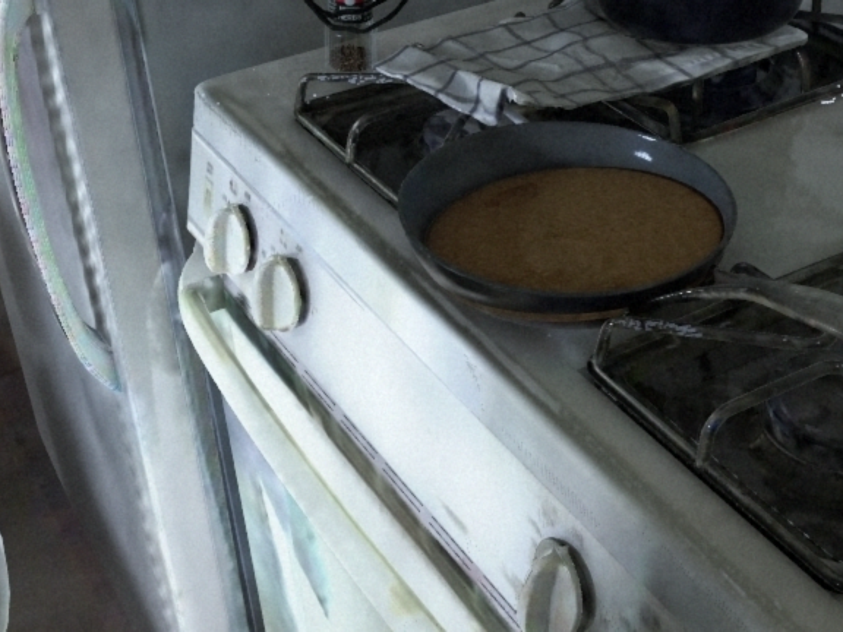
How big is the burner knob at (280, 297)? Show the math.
Real size ~ 5.8 cm
Edges: (280, 254), (280, 332)
Size in pixels = 332 - 254 = 78 px
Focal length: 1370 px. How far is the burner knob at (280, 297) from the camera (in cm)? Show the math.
Depth = focal length * real size / size in pixels = 1370 * 5.8 / 78 = 101.9 cm
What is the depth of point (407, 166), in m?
1.020
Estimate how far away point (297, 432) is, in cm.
105.4
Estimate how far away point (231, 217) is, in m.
1.012
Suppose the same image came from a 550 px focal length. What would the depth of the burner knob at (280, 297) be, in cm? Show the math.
Depth = focal length * real size / size in pixels = 550 * 5.8 / 78 = 40.9 cm
